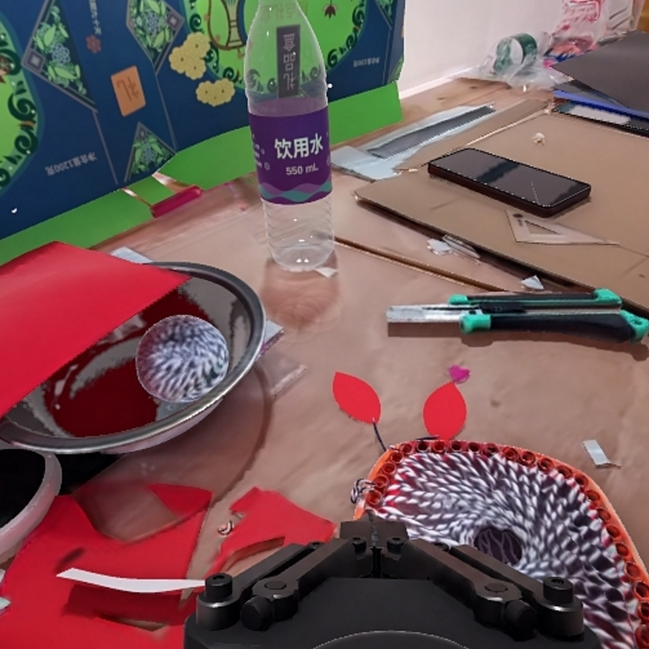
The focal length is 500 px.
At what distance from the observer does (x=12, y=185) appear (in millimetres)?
473

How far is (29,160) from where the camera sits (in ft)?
1.55

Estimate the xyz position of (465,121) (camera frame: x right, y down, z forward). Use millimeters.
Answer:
(206, -296, 734)

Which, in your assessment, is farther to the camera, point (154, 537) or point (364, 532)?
point (154, 537)

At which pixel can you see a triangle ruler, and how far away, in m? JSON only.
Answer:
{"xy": [524, 235], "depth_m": 0.448}

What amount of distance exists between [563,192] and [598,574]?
39.1 centimetres

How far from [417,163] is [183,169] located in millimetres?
278

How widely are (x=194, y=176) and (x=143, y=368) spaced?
1.204 feet

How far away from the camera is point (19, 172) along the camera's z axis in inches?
18.61

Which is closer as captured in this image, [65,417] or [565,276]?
[65,417]

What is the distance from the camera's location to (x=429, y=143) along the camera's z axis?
2.208 ft

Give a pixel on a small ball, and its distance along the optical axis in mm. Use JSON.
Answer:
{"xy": [194, 358], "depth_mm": 284}

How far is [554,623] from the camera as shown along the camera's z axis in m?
0.11

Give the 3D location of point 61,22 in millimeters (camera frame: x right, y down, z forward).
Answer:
(-228, -262, 440)

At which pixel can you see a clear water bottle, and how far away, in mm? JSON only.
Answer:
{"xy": [289, 69], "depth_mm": 348}

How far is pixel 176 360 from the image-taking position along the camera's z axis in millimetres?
281

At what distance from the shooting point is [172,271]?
350mm

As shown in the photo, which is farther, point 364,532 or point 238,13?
point 238,13

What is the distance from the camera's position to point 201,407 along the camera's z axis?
0.844 feet

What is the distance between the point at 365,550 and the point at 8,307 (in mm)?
298

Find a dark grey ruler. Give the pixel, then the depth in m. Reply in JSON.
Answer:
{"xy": [441, 127], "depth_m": 0.721}
